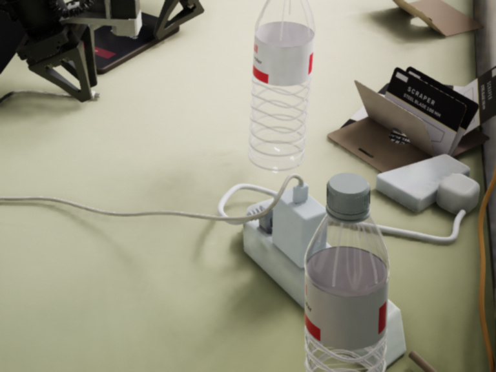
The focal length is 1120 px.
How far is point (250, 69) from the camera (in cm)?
144.8
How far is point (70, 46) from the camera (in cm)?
130.4
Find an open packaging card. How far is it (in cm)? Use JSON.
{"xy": [372, 137], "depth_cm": 130.2}
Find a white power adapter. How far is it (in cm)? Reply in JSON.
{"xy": [441, 176], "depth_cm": 120.9}
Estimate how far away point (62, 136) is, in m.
1.297
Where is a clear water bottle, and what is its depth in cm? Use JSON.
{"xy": [339, 249], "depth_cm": 81.2}
